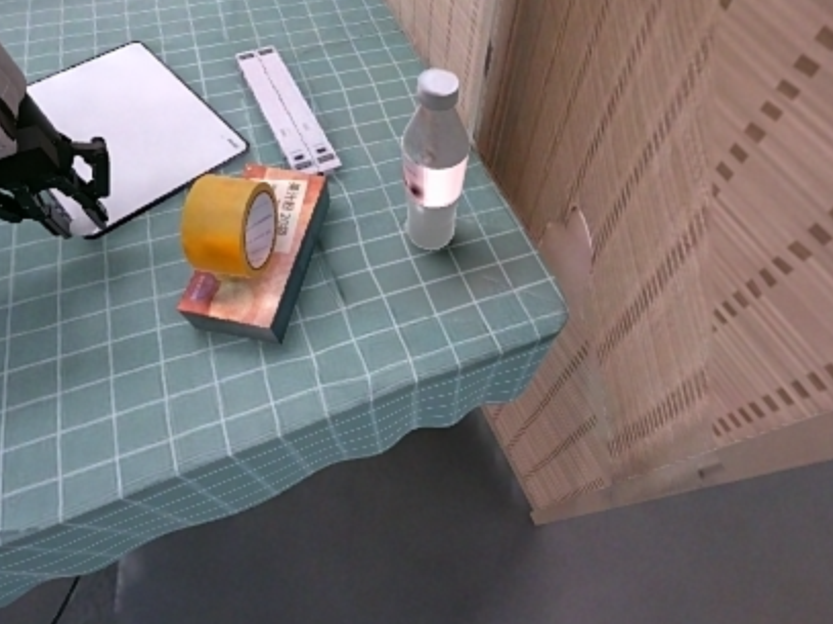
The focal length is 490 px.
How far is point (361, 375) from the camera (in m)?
0.510
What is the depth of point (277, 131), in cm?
65.3
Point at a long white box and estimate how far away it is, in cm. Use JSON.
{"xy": [301, 140], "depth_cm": 64.9}
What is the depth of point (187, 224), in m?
0.434
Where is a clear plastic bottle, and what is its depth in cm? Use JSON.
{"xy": [432, 131], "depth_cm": 44.4}
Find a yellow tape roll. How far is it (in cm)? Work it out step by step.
Location: (217, 221)
Endpoints: (223, 274), (235, 178)
Apparent span = √((235 - 223)² + (274 - 178)²) = 97 px
Actual span ≈ 9.0 cm
Depth = focal length · actual span / apparent span = 490 · 9.0 / 97 = 45.5 cm
